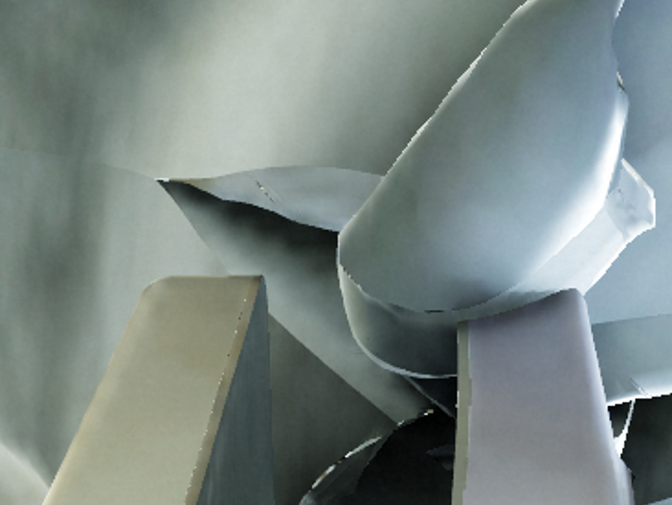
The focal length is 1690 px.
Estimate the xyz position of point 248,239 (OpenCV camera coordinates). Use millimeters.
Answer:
(-7, -1, 131)

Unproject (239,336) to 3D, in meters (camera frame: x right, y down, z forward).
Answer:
(-0.005, 0.004, 0.083)

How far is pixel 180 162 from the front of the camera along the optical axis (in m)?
0.14

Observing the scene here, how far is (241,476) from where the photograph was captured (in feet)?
0.26

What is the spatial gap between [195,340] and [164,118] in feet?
0.23

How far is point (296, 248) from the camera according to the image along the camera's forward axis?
13.1cm

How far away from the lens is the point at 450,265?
0.08 meters

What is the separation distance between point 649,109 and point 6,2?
88 millimetres

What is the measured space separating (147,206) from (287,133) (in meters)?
0.03

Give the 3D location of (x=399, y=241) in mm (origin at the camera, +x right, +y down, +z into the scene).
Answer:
(3, -1, 83)

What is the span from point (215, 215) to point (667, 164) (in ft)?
0.16

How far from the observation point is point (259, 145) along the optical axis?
4.66 inches

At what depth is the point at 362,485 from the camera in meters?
0.09

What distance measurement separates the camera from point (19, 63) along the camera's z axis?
0.546 feet

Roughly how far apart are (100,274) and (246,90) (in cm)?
3.2

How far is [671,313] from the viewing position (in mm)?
99

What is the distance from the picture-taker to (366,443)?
9.3 cm
